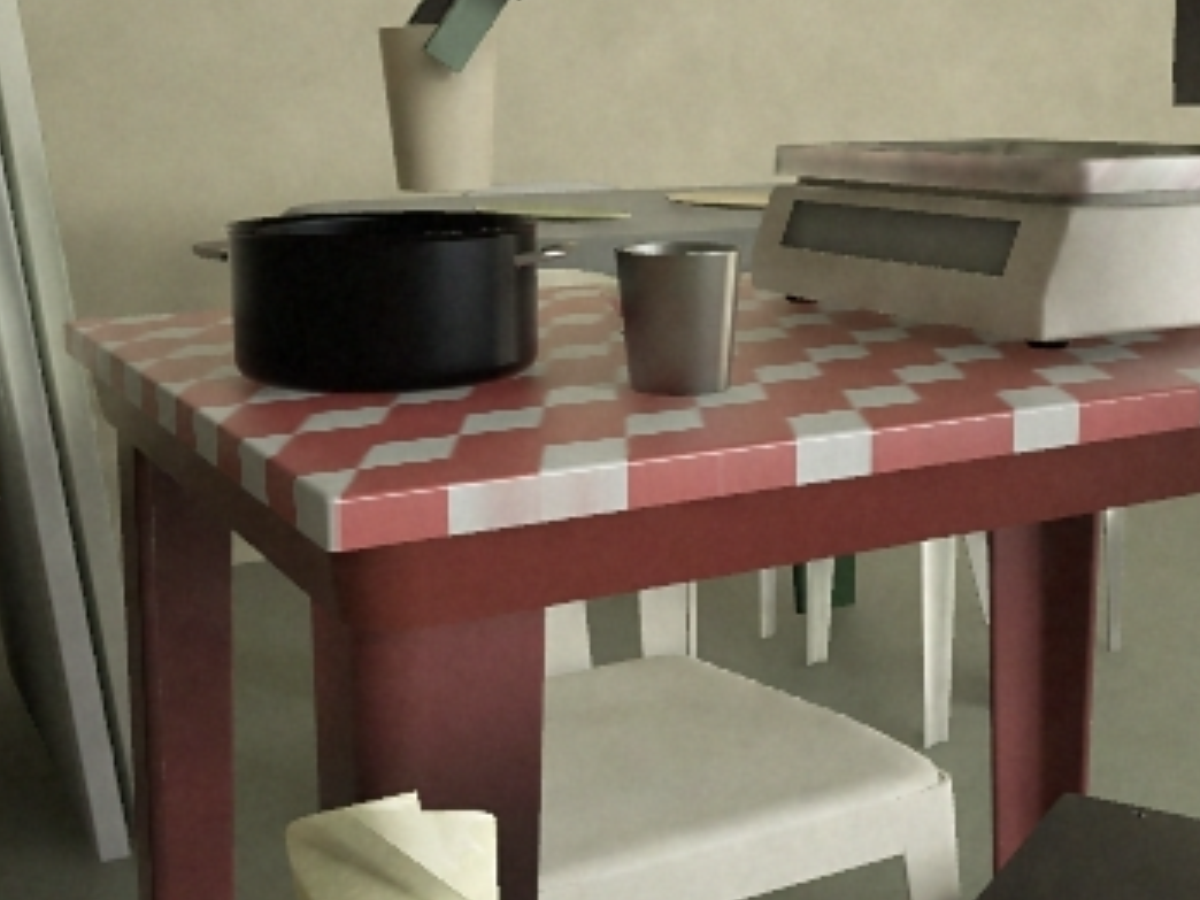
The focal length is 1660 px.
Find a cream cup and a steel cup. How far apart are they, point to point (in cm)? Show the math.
Cream cup: pixel (460, 129), depth ≈ 91.7 cm
Steel cup: pixel (694, 332), depth ≈ 85.9 cm
Difference in the image plane ≈ 17.2 cm
Depth difference = 91.7 − 85.9 = 5.8 cm
Total distance = √(difference in the image plane² + depth difference²) = √(17.2² + 5.8²) = 18.2 cm
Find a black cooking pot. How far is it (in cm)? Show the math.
Location: (436, 301)
Edge pixels: (231, 303), (537, 303)
Size in the image = 537 − 231 = 306 px
Real size ≈ 16.5 cm
Distance from the camera = focal length × real size / size in the image = 1660 × 16.5 / 306 = 89.5 cm
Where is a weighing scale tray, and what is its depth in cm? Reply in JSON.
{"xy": [946, 156], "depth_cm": 107.3}
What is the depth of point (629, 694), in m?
1.39
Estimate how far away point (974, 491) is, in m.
0.83
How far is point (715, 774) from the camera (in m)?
1.23
